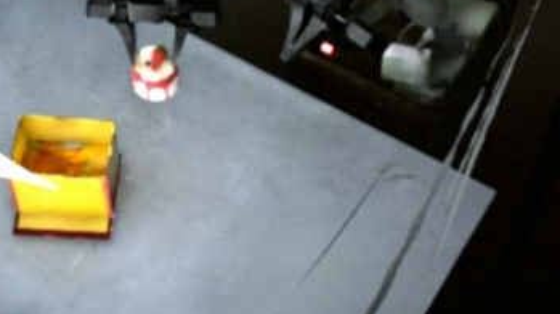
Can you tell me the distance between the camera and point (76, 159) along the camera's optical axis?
1974 mm

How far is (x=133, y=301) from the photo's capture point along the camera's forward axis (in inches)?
75.10

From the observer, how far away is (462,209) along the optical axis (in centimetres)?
199.4

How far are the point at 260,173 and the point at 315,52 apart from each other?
422 millimetres

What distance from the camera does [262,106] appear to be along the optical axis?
207.8 centimetres

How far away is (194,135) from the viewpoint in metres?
2.05

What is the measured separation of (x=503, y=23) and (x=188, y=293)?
0.86 m

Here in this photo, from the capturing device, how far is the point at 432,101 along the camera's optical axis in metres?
2.31

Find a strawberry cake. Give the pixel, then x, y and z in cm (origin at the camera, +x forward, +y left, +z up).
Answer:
(153, 71), at (197.3, 18.0, 12.2)

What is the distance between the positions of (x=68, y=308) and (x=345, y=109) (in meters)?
0.70

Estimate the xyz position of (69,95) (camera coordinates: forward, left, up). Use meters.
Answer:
(2.080, 0.315, 0.092)

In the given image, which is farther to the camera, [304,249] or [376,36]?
[304,249]

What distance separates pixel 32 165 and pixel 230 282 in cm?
32.8

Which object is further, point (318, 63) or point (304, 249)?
point (318, 63)

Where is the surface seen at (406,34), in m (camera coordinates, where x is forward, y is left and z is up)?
(2.399, -0.221, 0.214)

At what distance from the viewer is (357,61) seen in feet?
7.77

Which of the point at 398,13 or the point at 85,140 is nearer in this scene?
the point at 85,140

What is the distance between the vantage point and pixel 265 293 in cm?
191.8
